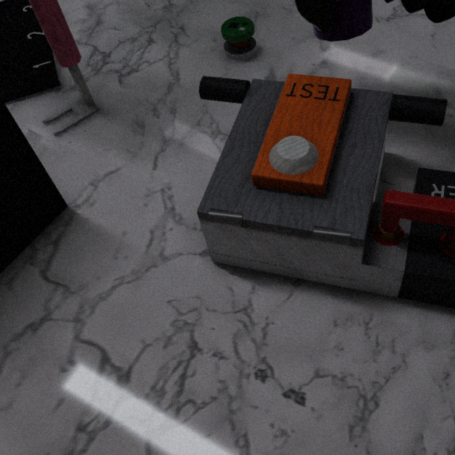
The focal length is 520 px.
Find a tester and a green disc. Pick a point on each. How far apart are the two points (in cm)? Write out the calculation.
Tester: at (309, 163), depth ≈ 32.1 cm
Green disc: at (238, 36), depth ≈ 48.9 cm
Difference in the image plane ≈ 14.5 cm
Depth difference = 48.9 - 32.1 = 16.8 cm
Distance = sqrt(difference in the image plane^2 + depth difference^2) = sqrt(14.5^2 + 16.8^2) = 22.2 cm
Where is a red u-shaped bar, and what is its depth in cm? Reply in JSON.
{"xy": [442, 214], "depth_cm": 29.5}
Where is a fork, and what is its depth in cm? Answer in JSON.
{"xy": [56, 33], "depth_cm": 42.3}
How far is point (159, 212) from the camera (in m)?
0.411
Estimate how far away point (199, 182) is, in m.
0.424
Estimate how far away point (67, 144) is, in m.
0.470
